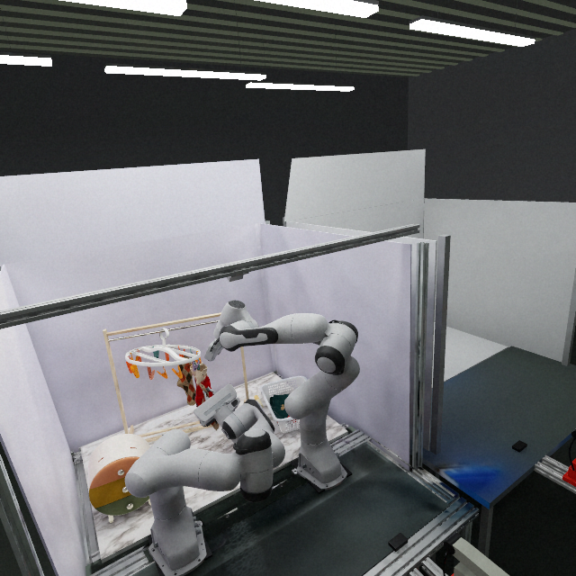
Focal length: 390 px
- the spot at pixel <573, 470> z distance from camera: 1.46 m
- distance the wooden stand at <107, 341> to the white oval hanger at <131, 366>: 0.16 m
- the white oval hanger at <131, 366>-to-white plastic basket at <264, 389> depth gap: 0.42 m
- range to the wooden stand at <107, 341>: 1.72 m
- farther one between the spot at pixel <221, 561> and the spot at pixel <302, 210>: the spot at pixel <302, 210>
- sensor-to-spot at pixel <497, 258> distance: 2.51 m
